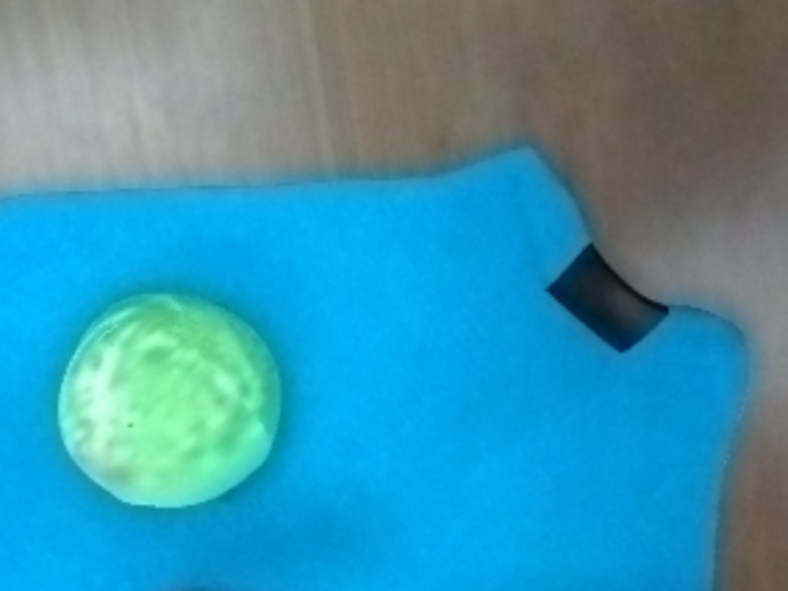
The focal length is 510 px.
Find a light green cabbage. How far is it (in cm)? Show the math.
Location: (167, 384)
Opposite edges: (169, 294), (169, 507)
Size in the image = 507 − 294 = 213 px
Actual size ≈ 5.8 cm
Distance from the camera = focal length × actual size / size in the image = 510 × 5.8 / 213 = 13.9 cm
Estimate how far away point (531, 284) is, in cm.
15.0
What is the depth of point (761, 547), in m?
0.159
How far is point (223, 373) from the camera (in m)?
0.134
